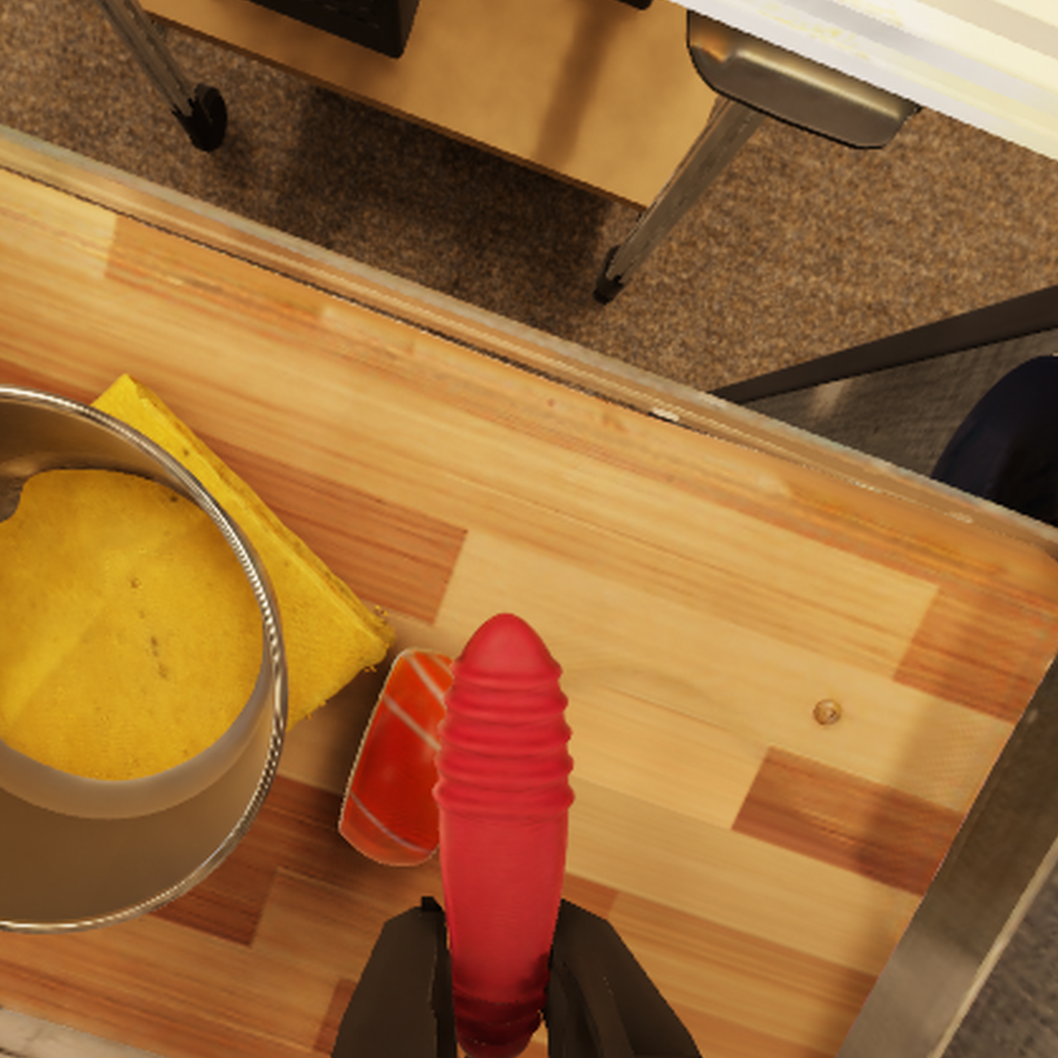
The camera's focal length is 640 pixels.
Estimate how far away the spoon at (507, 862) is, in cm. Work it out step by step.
Real size ≈ 2.1 cm
Edge pixels: (441, 862), (565, 862)
Apparent size = 565 − 441 = 124 px
Depth = focal length × real size / apparent size = 640 × 2.1 / 124 = 10.8 cm
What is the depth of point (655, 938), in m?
0.204
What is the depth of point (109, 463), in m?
0.166
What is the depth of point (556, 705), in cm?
10.9
